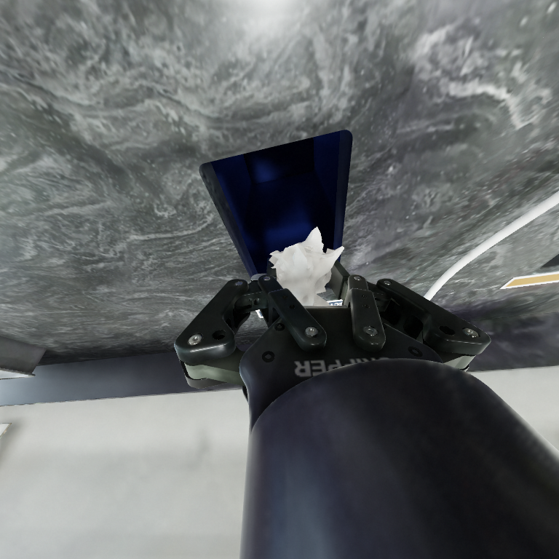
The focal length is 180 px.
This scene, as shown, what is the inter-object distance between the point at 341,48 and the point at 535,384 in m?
0.61

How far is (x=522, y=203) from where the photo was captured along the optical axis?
0.19 meters

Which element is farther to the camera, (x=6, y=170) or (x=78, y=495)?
(x=78, y=495)

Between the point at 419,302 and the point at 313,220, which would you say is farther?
the point at 313,220

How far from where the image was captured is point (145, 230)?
0.20 metres

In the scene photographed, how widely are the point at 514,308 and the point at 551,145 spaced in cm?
38.1

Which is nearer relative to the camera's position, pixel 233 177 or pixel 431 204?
pixel 431 204

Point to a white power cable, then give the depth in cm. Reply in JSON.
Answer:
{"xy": [538, 211], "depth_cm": 16.7}

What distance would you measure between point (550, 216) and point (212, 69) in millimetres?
370

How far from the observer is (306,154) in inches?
31.60

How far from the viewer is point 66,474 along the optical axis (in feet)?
1.26

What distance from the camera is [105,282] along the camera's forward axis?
0.871 ft

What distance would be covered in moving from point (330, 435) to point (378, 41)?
193mm

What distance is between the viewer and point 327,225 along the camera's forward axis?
0.57 m

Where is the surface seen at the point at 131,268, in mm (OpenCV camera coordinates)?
(-206, -15, 246)

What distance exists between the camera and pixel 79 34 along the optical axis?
10.2 centimetres

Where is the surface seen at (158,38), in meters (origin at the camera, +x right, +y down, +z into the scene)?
(-0.071, -0.140, 0.104)

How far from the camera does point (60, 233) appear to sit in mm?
200
